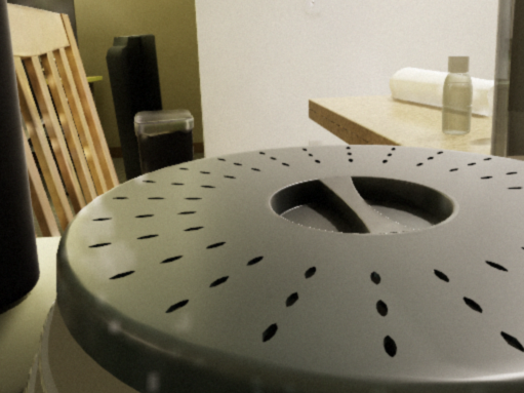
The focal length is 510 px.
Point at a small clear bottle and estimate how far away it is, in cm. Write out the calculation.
Position in the image: (459, 110)
Edge pixels: (457, 73), (457, 135)
Size in pixels = 135 − 73 = 62 px
True size ≈ 7.5 cm
Depth = focal length × true size ÷ size in pixels = 510 × 7.5 ÷ 62 = 61.7 cm
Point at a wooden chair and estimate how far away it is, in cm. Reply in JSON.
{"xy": [29, 31], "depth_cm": 74.1}
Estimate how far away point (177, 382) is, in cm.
10.1
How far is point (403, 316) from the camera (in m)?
0.11
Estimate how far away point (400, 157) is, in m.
0.25
